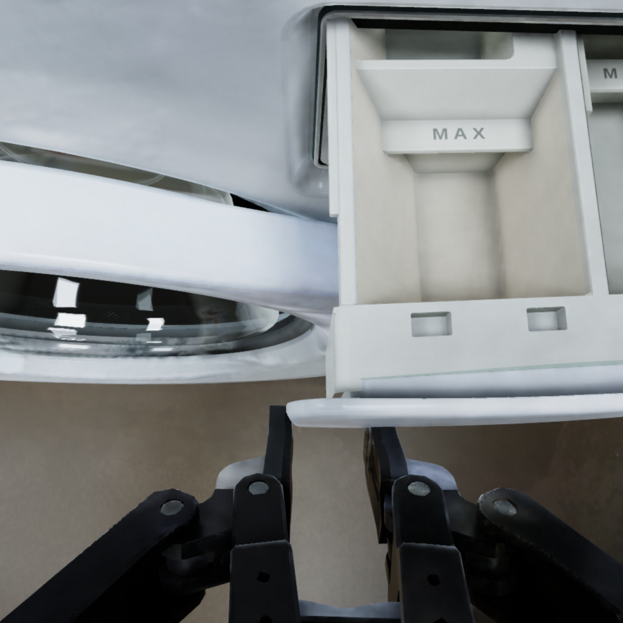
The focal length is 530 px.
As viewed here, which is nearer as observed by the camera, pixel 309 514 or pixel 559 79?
pixel 559 79

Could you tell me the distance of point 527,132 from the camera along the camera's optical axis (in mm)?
155

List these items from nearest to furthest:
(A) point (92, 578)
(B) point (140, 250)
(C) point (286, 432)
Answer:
(A) point (92, 578)
(C) point (286, 432)
(B) point (140, 250)

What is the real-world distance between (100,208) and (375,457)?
13.5 centimetres

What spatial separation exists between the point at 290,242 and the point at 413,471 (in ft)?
0.39

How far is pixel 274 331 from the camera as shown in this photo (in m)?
0.51

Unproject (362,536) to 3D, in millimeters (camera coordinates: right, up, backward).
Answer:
(89, -393, -916)

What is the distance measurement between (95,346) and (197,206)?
428 mm

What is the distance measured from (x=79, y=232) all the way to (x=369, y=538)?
859 mm

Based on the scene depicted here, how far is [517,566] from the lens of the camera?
0.403 ft

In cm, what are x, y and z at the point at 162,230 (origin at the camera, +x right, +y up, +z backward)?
(-5.8, 3.2, -20.6)

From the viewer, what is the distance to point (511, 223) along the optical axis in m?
0.17

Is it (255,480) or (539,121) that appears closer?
(255,480)

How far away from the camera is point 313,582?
89.8 cm

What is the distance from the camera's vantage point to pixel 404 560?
9.9cm

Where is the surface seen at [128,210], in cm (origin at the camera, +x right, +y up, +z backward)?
(-7.0, 3.9, -20.1)

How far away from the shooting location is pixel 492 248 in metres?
0.18

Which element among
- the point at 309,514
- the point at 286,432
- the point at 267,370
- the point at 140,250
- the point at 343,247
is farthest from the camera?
the point at 309,514

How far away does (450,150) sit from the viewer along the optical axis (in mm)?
152

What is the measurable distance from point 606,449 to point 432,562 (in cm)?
102.4

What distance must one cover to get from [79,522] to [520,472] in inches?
30.81

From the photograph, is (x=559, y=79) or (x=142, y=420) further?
(x=142, y=420)

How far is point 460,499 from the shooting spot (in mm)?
129
